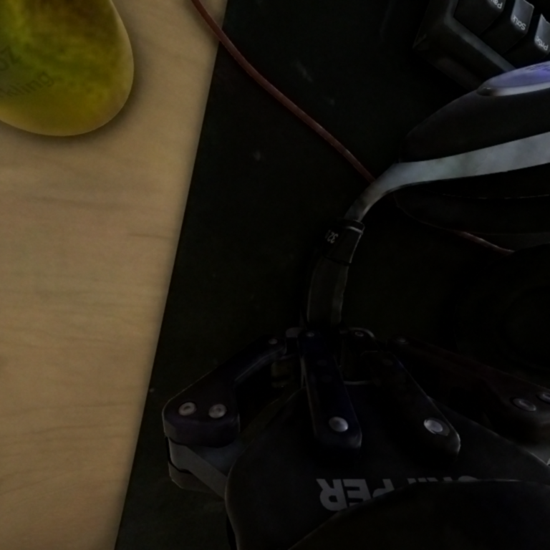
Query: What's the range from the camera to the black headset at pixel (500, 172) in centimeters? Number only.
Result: 10
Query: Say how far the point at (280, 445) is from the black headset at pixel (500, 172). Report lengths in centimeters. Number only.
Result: 13
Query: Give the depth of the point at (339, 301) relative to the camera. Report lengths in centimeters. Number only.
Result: 14
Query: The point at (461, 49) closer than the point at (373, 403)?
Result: no
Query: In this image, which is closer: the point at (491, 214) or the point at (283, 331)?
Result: point at (491, 214)
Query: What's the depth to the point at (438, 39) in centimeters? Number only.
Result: 14
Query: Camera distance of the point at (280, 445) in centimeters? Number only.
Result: 7
